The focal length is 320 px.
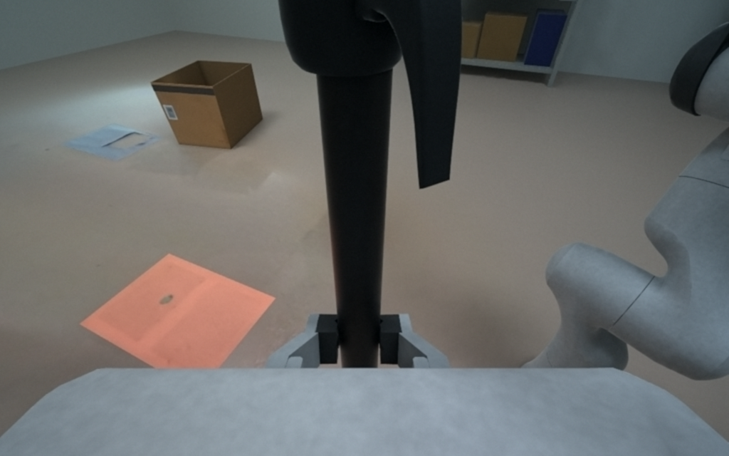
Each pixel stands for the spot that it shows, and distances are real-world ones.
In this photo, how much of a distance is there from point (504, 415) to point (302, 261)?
0.971 metres

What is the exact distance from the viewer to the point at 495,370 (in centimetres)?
11.1

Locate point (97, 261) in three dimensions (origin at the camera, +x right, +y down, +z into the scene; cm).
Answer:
(-85.7, 10.6, 103.5)

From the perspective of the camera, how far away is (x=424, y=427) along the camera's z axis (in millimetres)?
91

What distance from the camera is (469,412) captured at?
0.095m

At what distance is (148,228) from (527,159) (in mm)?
1624

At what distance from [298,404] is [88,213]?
59.88 inches

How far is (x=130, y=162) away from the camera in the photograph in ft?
4.946

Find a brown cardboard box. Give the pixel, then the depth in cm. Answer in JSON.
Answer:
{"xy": [211, 108], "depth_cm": 147.4}

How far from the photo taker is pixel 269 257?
1.048 meters

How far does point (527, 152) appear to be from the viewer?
1.585 metres

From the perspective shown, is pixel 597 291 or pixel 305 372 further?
pixel 597 291

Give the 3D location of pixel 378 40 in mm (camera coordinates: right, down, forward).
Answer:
(3, -41, 70)

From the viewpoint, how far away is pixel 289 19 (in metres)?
0.071

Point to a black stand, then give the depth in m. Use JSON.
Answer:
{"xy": [351, 50], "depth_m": 0.070}

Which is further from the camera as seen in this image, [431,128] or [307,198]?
[307,198]

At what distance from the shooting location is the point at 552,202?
1273 millimetres

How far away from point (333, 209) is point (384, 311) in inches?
32.57

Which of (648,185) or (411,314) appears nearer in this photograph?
(411,314)
